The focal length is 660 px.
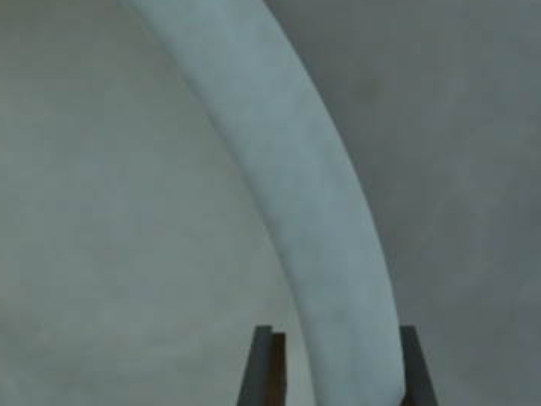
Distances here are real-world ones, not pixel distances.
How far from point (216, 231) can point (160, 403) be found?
0.281 ft

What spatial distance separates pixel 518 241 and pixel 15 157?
19.2 cm

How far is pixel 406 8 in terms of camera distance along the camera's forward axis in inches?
7.71

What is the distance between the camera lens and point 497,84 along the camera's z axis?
19.6 centimetres

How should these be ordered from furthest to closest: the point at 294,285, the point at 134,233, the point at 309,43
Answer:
the point at 134,233 → the point at 309,43 → the point at 294,285

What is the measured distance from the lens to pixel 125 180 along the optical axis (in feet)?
0.83

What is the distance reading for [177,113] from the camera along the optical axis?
234mm

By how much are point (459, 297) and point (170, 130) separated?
0.391 feet

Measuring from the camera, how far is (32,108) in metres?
0.25

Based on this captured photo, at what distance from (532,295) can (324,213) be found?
0.15m

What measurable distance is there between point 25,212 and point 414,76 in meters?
0.17

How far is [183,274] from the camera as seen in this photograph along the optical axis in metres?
0.26

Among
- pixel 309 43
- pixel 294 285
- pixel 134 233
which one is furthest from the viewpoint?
pixel 134 233

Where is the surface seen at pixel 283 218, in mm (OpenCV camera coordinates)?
(2, 2, 107)

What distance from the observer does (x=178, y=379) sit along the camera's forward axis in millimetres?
283

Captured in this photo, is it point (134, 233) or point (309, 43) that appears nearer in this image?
point (309, 43)

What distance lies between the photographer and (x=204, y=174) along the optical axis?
241mm

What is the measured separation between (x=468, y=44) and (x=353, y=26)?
0.120 ft

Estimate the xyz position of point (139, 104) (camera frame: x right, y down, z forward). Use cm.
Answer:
(-4.6, -3.5, 23.7)

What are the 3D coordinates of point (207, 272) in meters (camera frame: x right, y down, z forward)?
(-0.024, 0.027, 0.259)

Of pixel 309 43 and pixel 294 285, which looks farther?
pixel 309 43

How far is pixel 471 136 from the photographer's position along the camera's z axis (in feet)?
0.68
